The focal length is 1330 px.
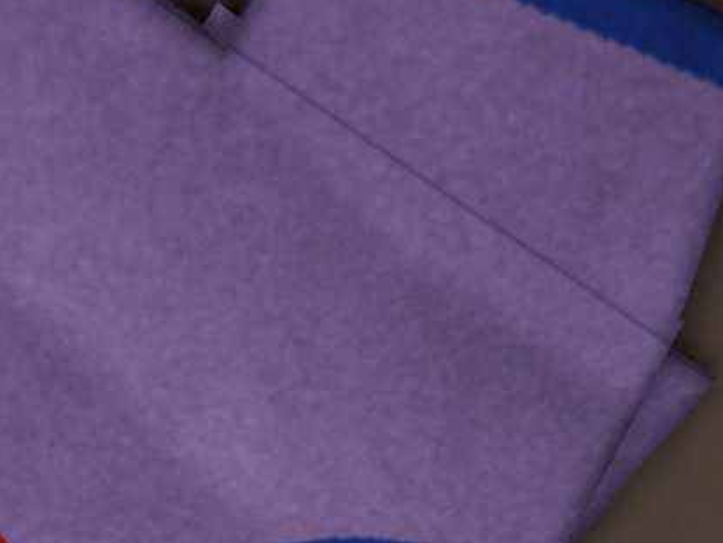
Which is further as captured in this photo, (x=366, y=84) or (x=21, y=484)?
(x=21, y=484)

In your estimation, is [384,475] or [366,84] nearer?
[366,84]

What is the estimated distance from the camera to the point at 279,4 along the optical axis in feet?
0.945

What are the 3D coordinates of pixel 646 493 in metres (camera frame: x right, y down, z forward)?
(0.072, 0.056, 0.338)

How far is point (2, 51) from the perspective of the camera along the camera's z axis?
0.954 ft

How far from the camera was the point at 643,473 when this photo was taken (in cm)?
33.6

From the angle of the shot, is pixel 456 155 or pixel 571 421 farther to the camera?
pixel 571 421

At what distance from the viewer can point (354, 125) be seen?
29.6 centimetres

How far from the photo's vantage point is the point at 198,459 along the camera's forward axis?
1.074 feet

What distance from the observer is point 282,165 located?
29.9 centimetres

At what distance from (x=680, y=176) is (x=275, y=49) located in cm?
9.5

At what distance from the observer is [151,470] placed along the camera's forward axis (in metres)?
0.329

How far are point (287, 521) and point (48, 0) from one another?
138mm

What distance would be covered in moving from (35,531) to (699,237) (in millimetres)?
178

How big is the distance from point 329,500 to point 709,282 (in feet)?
0.349

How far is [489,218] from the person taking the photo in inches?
11.92

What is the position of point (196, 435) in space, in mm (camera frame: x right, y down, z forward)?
(-40, 40, 325)

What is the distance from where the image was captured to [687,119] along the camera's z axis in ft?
0.970

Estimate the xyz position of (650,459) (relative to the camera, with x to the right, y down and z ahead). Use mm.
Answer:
(73, 47, 335)

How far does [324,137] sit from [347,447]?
78 millimetres

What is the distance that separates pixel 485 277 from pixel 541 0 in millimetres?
64
